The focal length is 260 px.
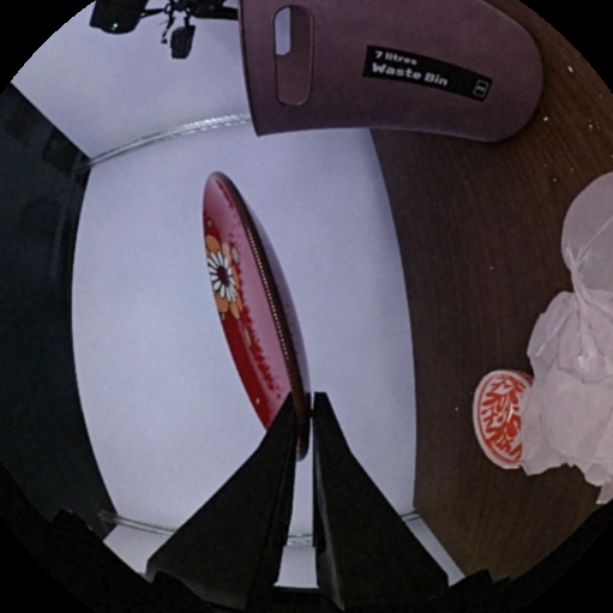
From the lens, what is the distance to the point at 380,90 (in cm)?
14.3

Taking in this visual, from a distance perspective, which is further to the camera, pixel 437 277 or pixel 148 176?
pixel 148 176

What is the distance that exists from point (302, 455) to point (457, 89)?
0.900 feet

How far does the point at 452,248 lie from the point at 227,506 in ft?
1.423

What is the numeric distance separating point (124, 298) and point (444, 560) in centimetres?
104.6

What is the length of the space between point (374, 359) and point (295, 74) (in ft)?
1.876

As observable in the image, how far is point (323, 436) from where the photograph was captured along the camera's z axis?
6.8 centimetres

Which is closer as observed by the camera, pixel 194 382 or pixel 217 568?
pixel 217 568

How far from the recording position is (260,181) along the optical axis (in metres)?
0.596

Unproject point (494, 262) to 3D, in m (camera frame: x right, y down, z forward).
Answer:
(0.248, -0.058, 0.271)

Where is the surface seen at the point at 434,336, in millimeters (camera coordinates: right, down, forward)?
(248, 58, 452)

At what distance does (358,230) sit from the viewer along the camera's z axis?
597 mm

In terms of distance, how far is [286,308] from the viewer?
70 millimetres

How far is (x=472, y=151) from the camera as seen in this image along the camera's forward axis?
0.261 metres

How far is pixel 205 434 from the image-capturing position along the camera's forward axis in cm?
53.5

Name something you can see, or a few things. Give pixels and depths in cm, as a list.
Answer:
- red plate (245,256): 12.8 cm

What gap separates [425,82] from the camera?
0.429ft

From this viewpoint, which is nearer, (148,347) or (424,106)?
(424,106)
